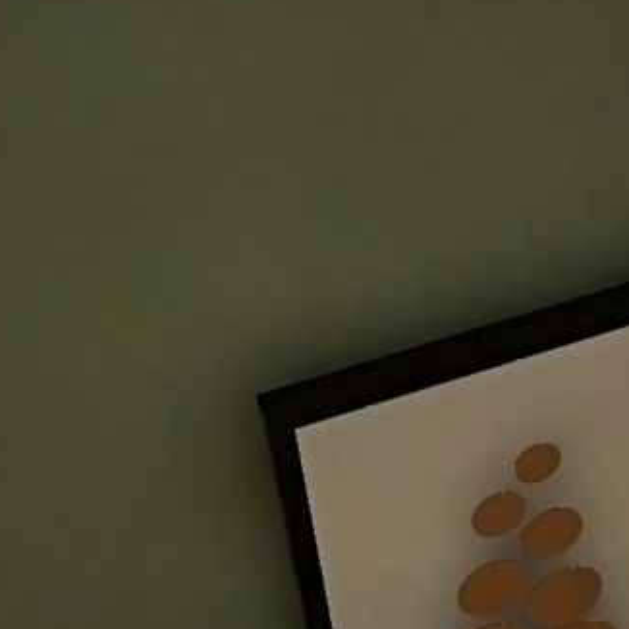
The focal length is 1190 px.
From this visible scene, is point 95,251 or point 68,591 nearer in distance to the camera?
point 95,251

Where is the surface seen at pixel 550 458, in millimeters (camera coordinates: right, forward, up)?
(186, 948, -112)

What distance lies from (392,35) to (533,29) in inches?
3.92

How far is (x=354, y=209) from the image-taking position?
0.81m

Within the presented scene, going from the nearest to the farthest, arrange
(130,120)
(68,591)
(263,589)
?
(130,120)
(68,591)
(263,589)

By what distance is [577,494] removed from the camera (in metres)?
0.98

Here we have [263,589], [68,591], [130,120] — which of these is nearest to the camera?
[130,120]

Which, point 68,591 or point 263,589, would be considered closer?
point 68,591

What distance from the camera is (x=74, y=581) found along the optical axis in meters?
0.92

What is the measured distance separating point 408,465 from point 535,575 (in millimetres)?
196

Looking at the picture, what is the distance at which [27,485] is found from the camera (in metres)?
0.85

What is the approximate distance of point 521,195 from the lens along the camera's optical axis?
0.85m

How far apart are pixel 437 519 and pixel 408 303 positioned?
189 mm

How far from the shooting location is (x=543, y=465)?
0.95 meters

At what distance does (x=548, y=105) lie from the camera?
32.07 inches

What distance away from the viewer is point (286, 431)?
0.85 meters

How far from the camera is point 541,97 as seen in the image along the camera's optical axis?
80.9 cm

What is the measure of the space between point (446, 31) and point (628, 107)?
6.26 inches

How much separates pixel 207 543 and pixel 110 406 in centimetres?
16.2

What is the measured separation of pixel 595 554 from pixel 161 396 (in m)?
0.42

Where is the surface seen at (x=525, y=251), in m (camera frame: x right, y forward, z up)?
(0.155, 0.879, 0.046)

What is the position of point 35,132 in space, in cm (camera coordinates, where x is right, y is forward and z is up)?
(-16.9, 71.1, 11.0)
